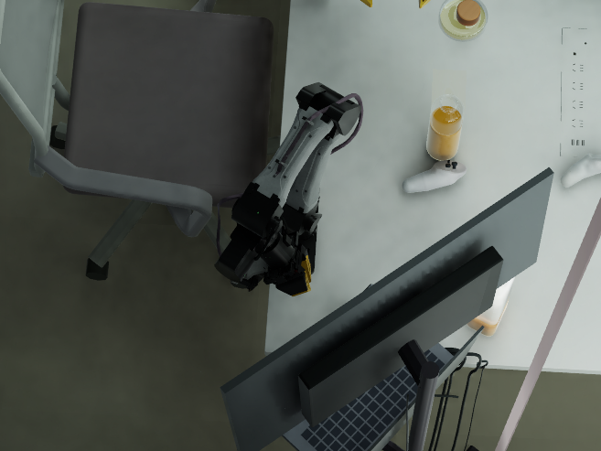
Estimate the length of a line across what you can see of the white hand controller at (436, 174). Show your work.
True size ≈ 13.4 cm
Endpoints: (402, 184), (466, 167)
Size in the image = √((466 - 402)² + (184 - 167)²) = 66 px
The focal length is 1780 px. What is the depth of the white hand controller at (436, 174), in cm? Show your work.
Distance = focal length · true size / size in the image = 1780 · 13.4 / 66 = 361.4 cm
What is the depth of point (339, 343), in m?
2.77
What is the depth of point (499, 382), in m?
4.21
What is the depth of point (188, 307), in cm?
426.5
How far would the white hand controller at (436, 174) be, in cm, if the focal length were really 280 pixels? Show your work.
Distance = focal length · true size / size in the image = 280 · 13.4 / 66 = 56.8 cm
